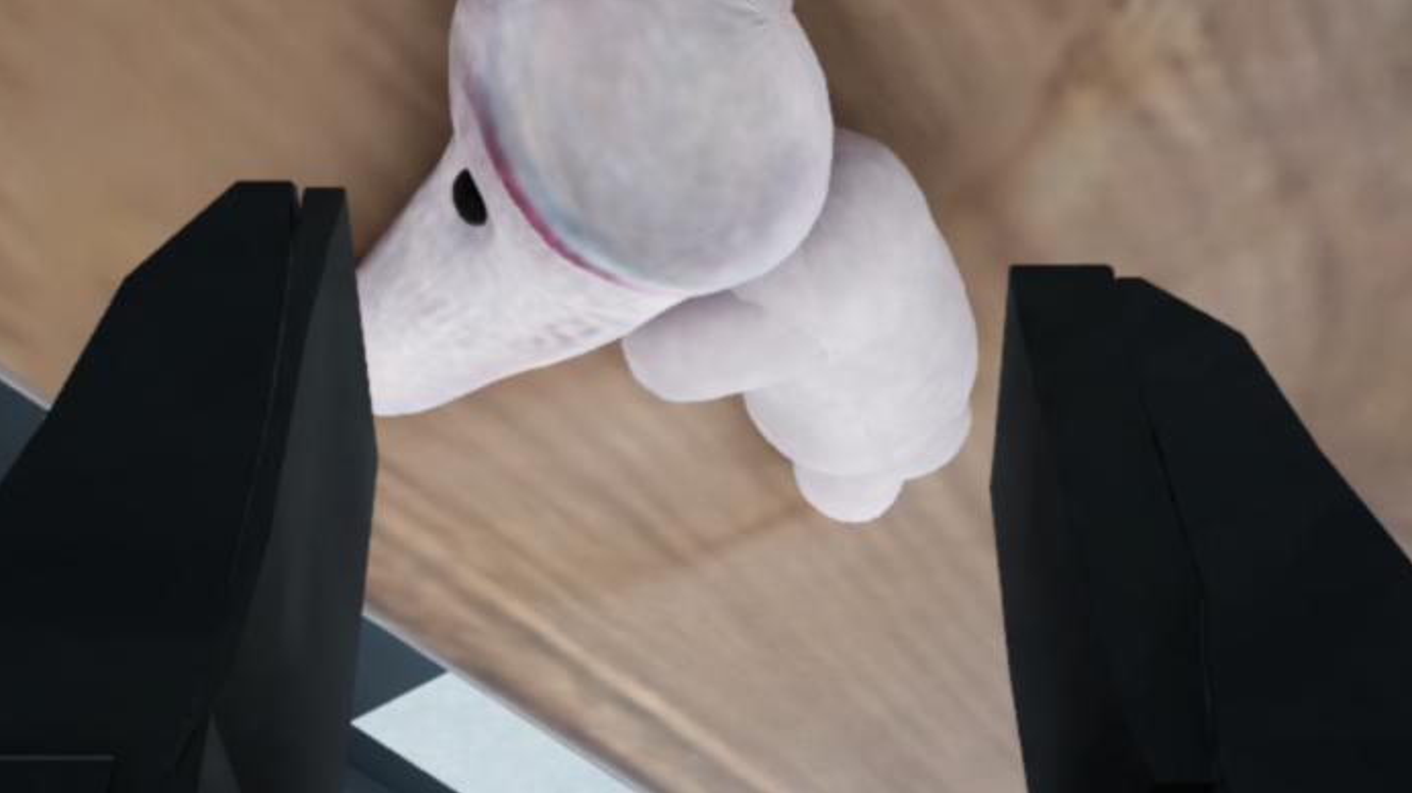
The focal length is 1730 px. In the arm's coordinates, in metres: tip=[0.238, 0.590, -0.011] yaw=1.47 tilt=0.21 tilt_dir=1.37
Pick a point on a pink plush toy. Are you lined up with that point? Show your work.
Pink plush toy: at (686, 215)
Spot straight below the gripper: (645, 242)
Offset right in the image ~ 0.003 m
Offset up in the image ~ 0.000 m
Image right, in the arm's axes = (cos(yaw), sin(yaw)) = (cos(1.47), sin(1.47)) = (0.101, 0.995)
Image up, in the arm's axes = (-sin(yaw), cos(yaw)) = (-0.995, 0.101)
Move = offset right * image right + offset up * image up = 0.003 * (0.101, 0.995) + 0.000 * (-0.995, 0.101) = (0.000, 0.003) m
New position = tip + move = (0.238, 0.590) + (0.000, 0.003) = (0.238, 0.593) m
Length of the move = sqrt(0.000**2 + 0.003**2) = 0.003 m
Lined up (within 0.02 m)? 0.003 < 0.02, so yes
